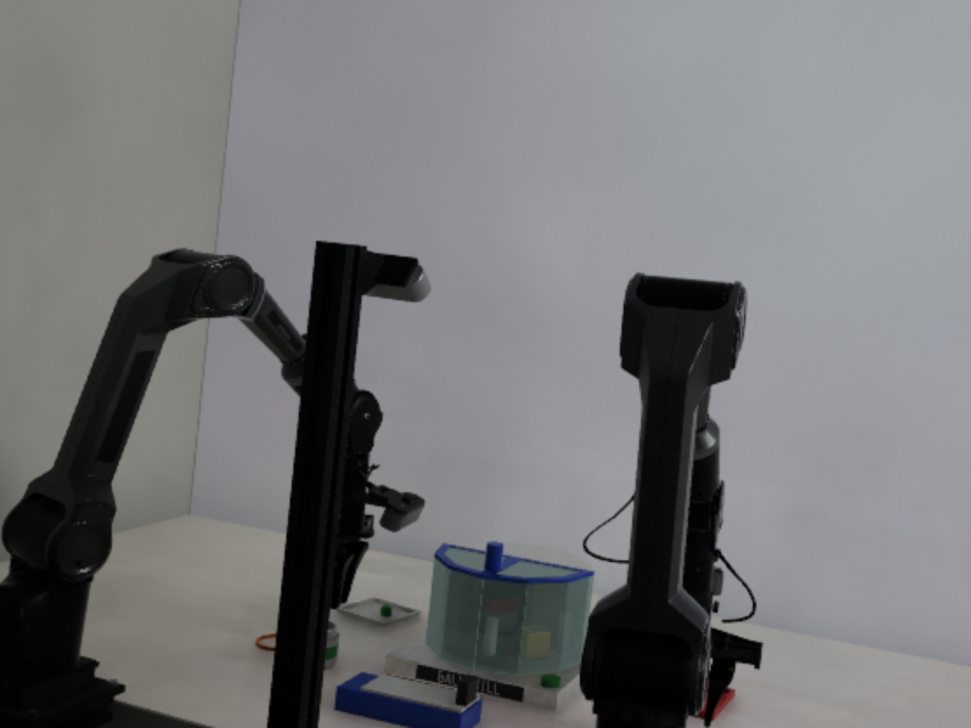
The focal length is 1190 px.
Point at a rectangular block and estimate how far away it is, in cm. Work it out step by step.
Location: (357, 700)
Edge pixels: (335, 704), (481, 706)
Span in the image = sqrt((481 - 335)^2 + (706 - 704)^2) = 146 px
Real span ≈ 15.1 cm
Depth = focal length * real span / span in the image = 1190 * 15.1 / 146 = 123.1 cm
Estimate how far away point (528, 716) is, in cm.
126.2
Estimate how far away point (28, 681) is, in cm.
107.8
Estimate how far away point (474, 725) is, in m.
1.217
